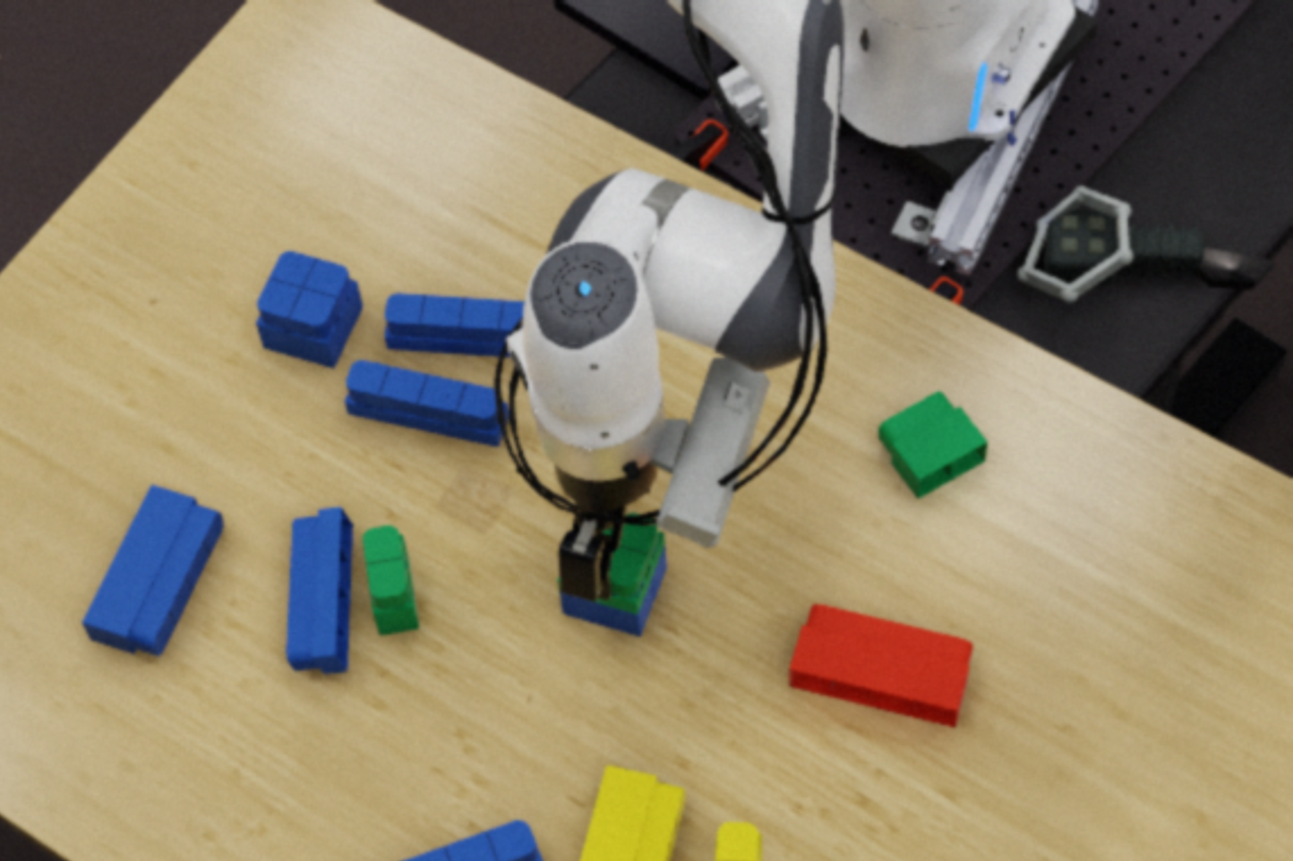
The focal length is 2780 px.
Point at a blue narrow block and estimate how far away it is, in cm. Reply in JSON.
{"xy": [422, 406], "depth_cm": 216.5}
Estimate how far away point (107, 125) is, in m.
3.344
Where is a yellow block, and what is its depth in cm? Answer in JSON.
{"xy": [637, 828], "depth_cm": 198.6}
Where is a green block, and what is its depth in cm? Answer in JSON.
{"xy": [918, 447], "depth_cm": 212.3}
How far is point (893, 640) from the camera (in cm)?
204.7
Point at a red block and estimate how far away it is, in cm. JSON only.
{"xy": [936, 669], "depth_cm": 203.1}
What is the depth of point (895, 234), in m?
2.337
